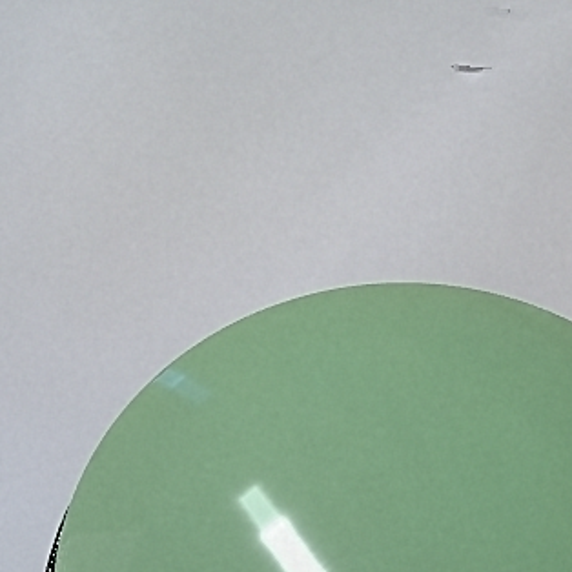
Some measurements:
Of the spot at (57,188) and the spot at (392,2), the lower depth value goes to the spot at (57,188).
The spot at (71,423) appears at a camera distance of 253 mm.
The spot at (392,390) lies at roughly 108 mm from the camera.
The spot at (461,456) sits 100 mm from the camera.
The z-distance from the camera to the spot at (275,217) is 297 mm.
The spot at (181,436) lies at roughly 110 mm from the camera.
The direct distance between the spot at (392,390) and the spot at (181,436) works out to 22 mm.
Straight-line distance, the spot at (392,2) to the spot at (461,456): 288 mm.
